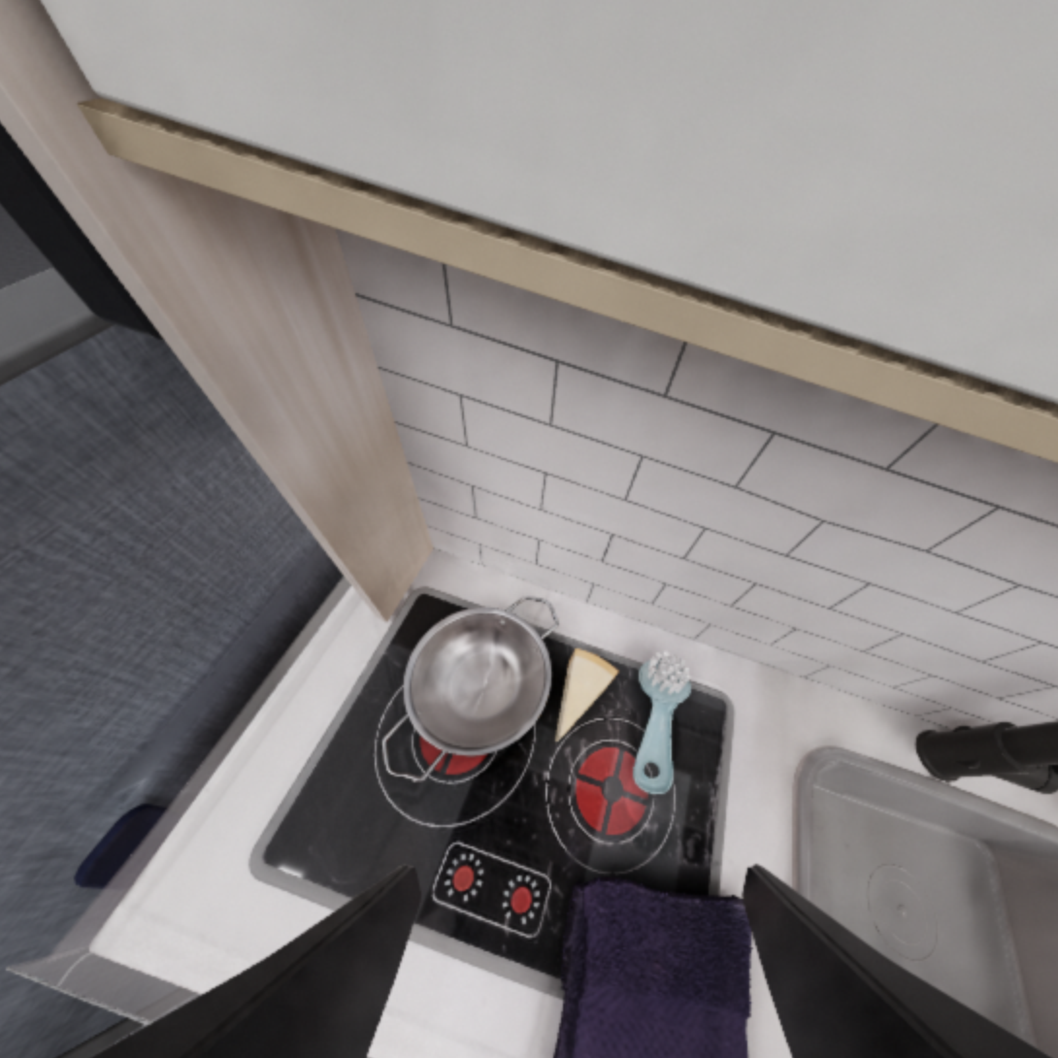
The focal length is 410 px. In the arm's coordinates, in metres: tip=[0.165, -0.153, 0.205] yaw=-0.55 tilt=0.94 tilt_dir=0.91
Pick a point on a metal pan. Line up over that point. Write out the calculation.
Metal pan: pixel (466, 680)
Where the gripper would land: (536, 828)
Gap right in the picture ≈ -0.058 m
Gap up in the picture ≈ 0.090 m
Picture right, in the arm's axes = (cos(yaw), sin(yaw)) = (cos(-0.55), sin(-0.55)) = (0.853, -0.523)
Picture up, in the arm's axes = (-sin(yaw), cos(yaw)) = (0.523, 0.853)
Move = gap right × picture right + gap up × picture up = -0.058 × (0.853, -0.523) + 0.090 × (0.523, 0.853) = (-0.002, 0.107) m
Target = tip + move = (0.165, -0.153) + (-0.002, 0.107) = (0.163, -0.046) m
Distance to move = √((-0.002)² + 0.107²) = 0.107 m
Lined up before moving (within 0.02 m)? 0.107 ≥ 0.02, so no
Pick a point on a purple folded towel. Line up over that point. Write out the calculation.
Purple folded towel: pixel (635, 971)
Where the gripper would land: (536, 828)
Gap right in the picture ≈ 0.058 m
Gap up in the picture ≈ -0.063 m
Picture right, in the arm's axes = (cos(yaw), sin(yaw)) = (cos(-0.55), sin(-0.55)) = (0.853, -0.523)
Picture up, in the arm's axes = (-sin(yaw), cos(yaw)) = (0.523, 0.853)
Move = gap right × picture right + gap up × picture up = 0.058 × (0.853, -0.523) + (-0.063) × (0.523, 0.853) = (0.017, -0.084) m
Target = tip + move = (0.165, -0.153) + (0.017, -0.084) = (0.182, -0.237) m
Distance to move = √(0.017² + (-0.084)²) = 0.086 m
Lined up before moving (within 0.02 m)? 0.086 ≥ 0.02, so no
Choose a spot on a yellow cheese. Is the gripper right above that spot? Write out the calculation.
Yellow cheese: pixel (583, 692)
Where the gripper would land: (536, 828)
Gap right in the picture ≈ 0.024 m
Gap up in the picture ≈ 0.077 m
Picture right, in the arm's axes = (cos(yaw), sin(yaw)) = (cos(-0.55), sin(-0.55)) = (0.853, -0.523)
Picture up, in the arm's axes = (-sin(yaw), cos(yaw)) = (0.523, 0.853)
Move = gap right × picture right + gap up × picture up = 0.024 × (0.853, -0.523) + 0.077 × (0.523, 0.853) = (0.061, 0.053) m
Target = tip + move = (0.165, -0.153) + (0.061, 0.053) = (0.226, -0.100) m
Distance to move = √(0.061² + 0.053²) = 0.081 m
Lined up (within 0.02 m)? 0.081 ≥ 0.02, so no
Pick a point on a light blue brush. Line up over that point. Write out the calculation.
Light blue brush: pixel (674, 684)
Where the gripper would land: (536, 828)
Gap right in the picture ≈ 0.093 m
Gap up in the picture ≈ 0.086 m
Picture right, in the arm's axes = (cos(yaw), sin(yaw)) = (cos(-0.55), sin(-0.55)) = (0.853, -0.523)
Picture up, in the arm's axes = (-sin(yaw), cos(yaw)) = (0.523, 0.853)
Move = gap right × picture right + gap up × picture up = 0.093 × (0.853, -0.523) + 0.086 × (0.523, 0.853) = (0.124, 0.025) m
Target = tip + move = (0.165, -0.153) + (0.124, 0.025) = (0.289, -0.128) m
Distance to move = √(0.124² + 0.025²) = 0.126 m
Lined up before moving (within 0.02 m)? 0.126 ≥ 0.02, so no
